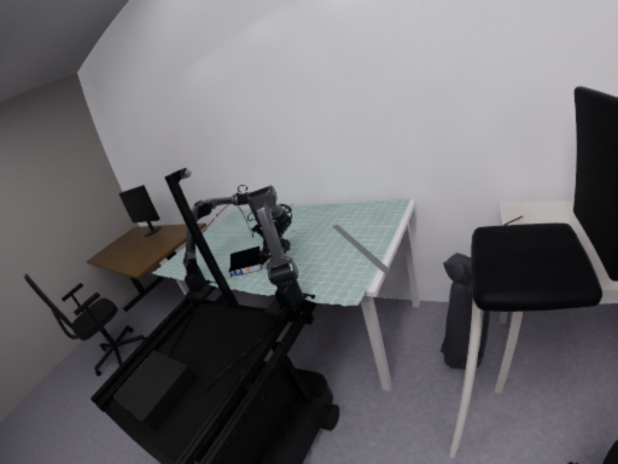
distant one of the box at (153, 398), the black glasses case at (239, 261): The black glasses case
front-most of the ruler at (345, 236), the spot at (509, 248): The spot at (509, 248)
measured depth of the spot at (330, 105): 151 cm
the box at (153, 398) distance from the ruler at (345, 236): 108 cm
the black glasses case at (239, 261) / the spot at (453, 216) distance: 115 cm
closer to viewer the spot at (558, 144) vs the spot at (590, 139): The spot at (590, 139)
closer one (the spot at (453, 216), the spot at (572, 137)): The spot at (572, 137)
